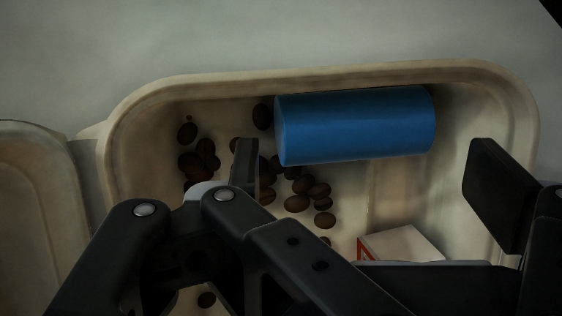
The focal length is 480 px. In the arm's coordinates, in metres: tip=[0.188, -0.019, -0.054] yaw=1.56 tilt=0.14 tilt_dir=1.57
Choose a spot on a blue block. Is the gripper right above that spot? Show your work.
Blue block: pixel (369, 113)
Spot straight below the gripper: (348, 141)
Offset right in the image ≈ 0.009 m
Offset up in the image ≈ 0.010 m
Image right, in the arm's axes = (cos(yaw), sin(yaw)) = (cos(1.56), sin(1.56)) = (0.011, 1.000)
Image up, in the arm's axes = (-sin(yaw), cos(yaw)) = (-1.000, 0.011)
Move = offset right × image right + offset up × image up = 0.009 × (0.011, 1.000) + 0.010 × (-1.000, 0.011) = (-0.010, 0.009) m
New position = tip + move = (0.188, -0.019) + (-0.010, 0.009) = (0.178, -0.010) m
Length of the move = √((-0.010)² + 0.009²) = 0.013 m
Lined up (within 0.02 m)? 0.013 < 0.02, so yes
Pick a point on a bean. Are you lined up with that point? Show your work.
Bean: pixel (203, 148)
Spot straight below the gripper: (348, 141)
Offset right in the image ≈ -0.054 m
Offset up in the image ≈ -0.010 m
Image right, in the arm's axes = (cos(yaw), sin(yaw)) = (cos(1.56), sin(1.56)) = (0.011, 1.000)
Image up, in the arm's axes = (-sin(yaw), cos(yaw)) = (-1.000, 0.011)
Move = offset right × image right + offset up × image up = -0.054 × (0.011, 1.000) + (-0.010) × (-1.000, 0.011) = (0.009, -0.054) m
New position = tip + move = (0.188, -0.019) + (0.009, -0.054) = (0.197, -0.073) m
Length of the move = √(0.009² + (-0.054)²) = 0.055 m
Lined up (within 0.02 m)? 0.055 ≥ 0.02, so no
